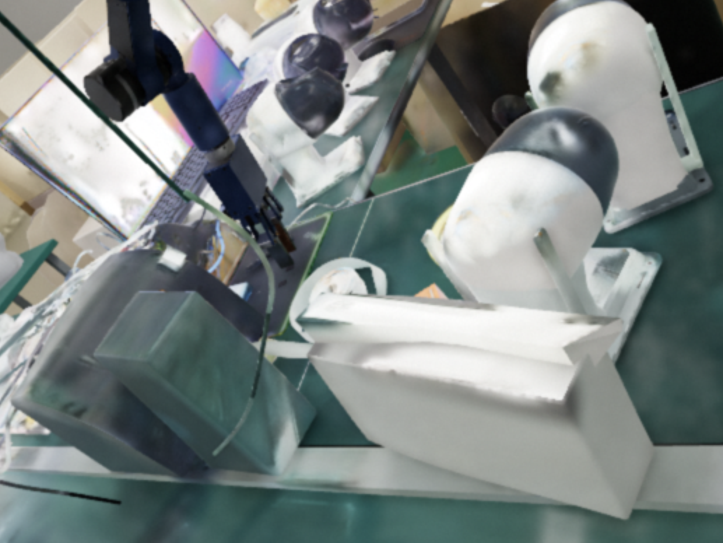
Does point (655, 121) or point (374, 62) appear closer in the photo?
point (655, 121)

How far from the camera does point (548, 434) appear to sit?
432mm

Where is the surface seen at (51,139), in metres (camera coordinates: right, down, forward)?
(-0.542, -0.231, 1.118)

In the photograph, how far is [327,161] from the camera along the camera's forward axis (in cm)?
112.1

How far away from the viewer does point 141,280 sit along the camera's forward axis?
835 mm

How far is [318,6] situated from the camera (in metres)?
1.230

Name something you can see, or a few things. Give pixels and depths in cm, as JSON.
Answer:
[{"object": "white box", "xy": [599, 336], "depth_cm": 41.3}]

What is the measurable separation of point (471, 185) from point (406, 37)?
3.084 feet

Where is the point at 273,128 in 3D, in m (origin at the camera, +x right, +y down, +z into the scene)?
(-0.138, -0.224, 1.018)

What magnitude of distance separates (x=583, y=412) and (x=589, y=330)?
5.0 centimetres

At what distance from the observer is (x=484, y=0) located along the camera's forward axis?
6.128 feet

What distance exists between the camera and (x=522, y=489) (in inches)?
20.09

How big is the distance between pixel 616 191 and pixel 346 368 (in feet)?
0.978

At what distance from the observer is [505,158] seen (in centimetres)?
49.6

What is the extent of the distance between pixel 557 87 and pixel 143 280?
54.9 centimetres

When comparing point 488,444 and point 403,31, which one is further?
point 403,31

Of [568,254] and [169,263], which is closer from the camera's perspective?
[568,254]

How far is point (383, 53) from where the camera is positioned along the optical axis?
1308 millimetres
